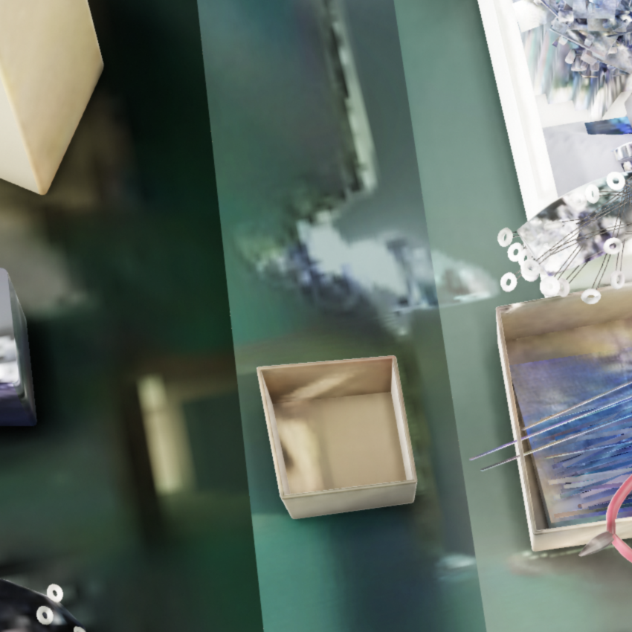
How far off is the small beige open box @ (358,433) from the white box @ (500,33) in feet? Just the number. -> 1.3
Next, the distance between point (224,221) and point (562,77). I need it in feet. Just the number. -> 1.1
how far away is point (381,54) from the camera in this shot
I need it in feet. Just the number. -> 7.2
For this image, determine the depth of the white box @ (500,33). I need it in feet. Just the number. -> 6.8
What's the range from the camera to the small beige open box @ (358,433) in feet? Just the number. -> 6.7
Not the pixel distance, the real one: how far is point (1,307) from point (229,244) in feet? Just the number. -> 0.8
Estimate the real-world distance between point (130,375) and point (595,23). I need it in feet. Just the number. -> 1.7
